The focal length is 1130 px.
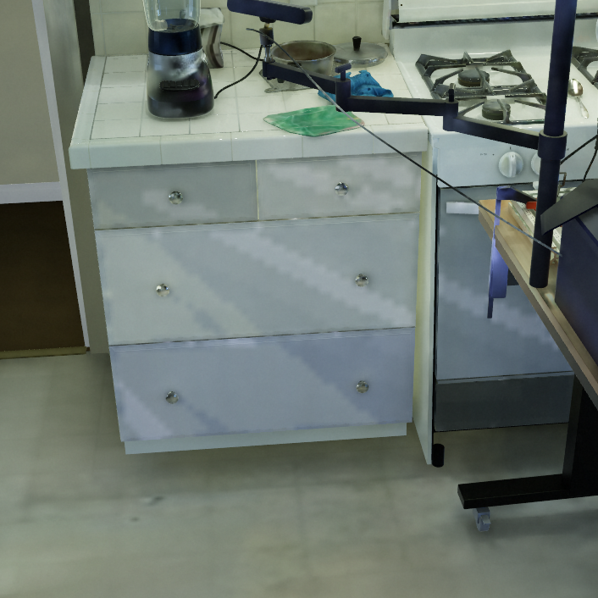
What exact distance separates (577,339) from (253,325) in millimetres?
1044

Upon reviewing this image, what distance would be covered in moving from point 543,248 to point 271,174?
77.6cm

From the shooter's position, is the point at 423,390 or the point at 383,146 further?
the point at 423,390

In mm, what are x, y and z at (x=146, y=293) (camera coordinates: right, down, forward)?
(-357, -13, 2661)

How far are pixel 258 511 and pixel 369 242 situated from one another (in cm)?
72.1

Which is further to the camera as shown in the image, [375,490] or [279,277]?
[375,490]

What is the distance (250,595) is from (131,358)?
0.633 metres

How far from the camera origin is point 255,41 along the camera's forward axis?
3.004m

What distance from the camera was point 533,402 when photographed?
2791 mm

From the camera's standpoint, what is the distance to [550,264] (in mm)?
2075

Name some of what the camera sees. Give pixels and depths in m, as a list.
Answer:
- broiler drawer (490, 392): 2.768 m
- burner grate (429, 63): 2.907 m
- counter drawer (354, 284): 2.695 m
- blender (170, 75): 2.564 m

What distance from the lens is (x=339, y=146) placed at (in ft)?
8.188

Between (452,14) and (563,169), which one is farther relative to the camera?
(452,14)

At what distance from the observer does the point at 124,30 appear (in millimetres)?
2961

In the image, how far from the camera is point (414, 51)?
9.653 ft

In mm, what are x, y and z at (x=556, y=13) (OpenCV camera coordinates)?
(402, -446, 1769)

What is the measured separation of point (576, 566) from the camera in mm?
2601

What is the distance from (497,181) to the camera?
250.9 centimetres
